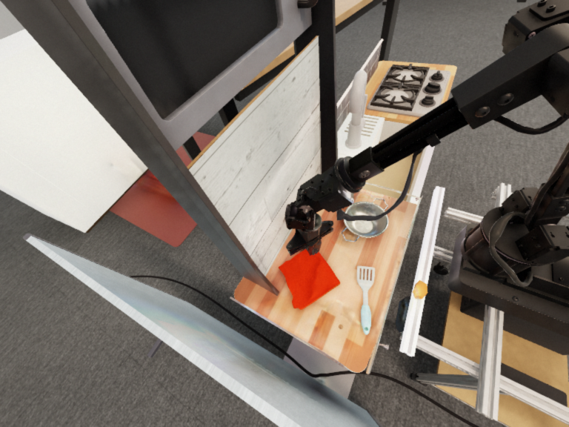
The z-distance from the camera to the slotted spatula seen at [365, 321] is 41.2 cm.
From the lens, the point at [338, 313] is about 43.7 cm away.
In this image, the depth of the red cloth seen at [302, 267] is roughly 49.0 cm.
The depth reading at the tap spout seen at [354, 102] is 50.1 cm.
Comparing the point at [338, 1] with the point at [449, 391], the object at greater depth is the point at [338, 1].
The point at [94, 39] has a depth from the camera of 12.1 cm.
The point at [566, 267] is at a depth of 33.4 cm.
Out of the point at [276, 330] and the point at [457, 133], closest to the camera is the point at [276, 330].
